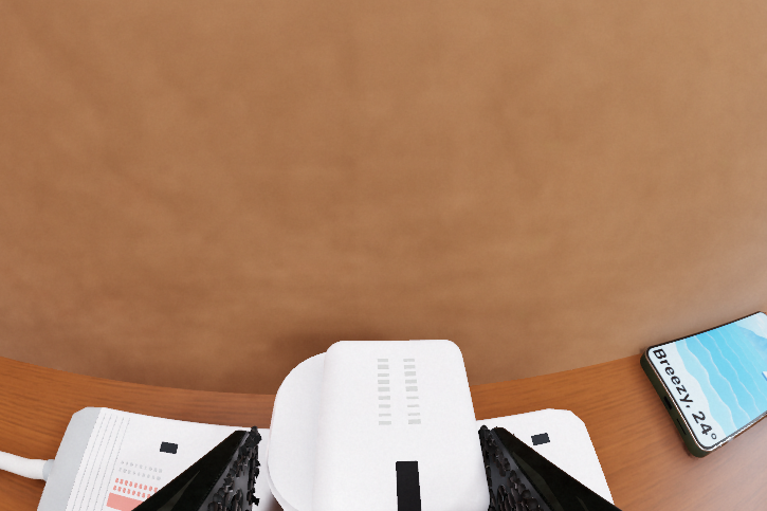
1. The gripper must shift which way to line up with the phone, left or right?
Right
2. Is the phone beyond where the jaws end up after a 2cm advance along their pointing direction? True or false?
True
